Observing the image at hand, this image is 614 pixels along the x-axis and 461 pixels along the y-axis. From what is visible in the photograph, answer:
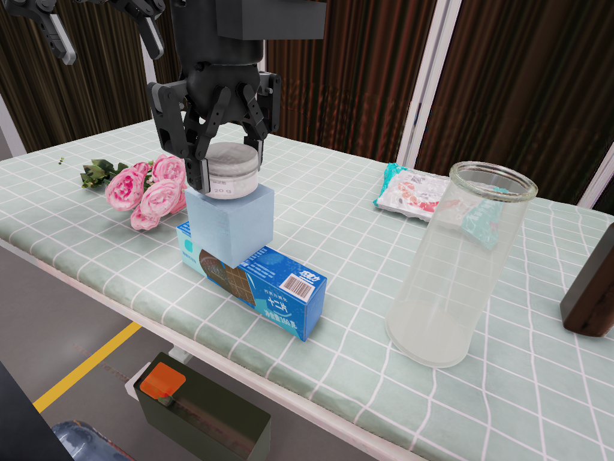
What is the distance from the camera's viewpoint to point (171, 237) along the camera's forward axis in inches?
19.87

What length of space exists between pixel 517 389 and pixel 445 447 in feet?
0.370

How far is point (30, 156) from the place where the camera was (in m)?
0.692

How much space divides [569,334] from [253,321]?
39.3 cm

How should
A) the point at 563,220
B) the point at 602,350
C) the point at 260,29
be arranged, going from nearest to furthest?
the point at 260,29
the point at 602,350
the point at 563,220

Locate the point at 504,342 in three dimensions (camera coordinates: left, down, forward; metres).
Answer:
(-0.235, 0.133, 0.391)

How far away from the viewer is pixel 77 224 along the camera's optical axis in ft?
1.681

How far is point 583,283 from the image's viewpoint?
1.310 feet

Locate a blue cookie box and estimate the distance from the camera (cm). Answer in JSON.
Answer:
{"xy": [279, 284], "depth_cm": 35.5}

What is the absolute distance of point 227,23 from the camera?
0.216m

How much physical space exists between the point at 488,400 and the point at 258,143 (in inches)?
14.01

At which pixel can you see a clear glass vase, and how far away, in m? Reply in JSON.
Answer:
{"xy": [444, 311], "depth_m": 0.319}

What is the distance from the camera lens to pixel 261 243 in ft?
1.313

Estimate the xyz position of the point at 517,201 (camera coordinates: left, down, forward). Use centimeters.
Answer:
(-16.9, -2.3, 26.4)

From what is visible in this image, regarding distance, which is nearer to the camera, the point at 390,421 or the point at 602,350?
the point at 390,421

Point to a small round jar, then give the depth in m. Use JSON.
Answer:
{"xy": [242, 185], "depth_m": 0.336}

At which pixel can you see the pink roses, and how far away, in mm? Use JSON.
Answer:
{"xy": [131, 191], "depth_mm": 466}

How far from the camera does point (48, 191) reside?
58.3 cm

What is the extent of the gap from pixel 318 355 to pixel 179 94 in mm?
287

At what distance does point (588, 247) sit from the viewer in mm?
579

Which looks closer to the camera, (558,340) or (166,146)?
(166,146)
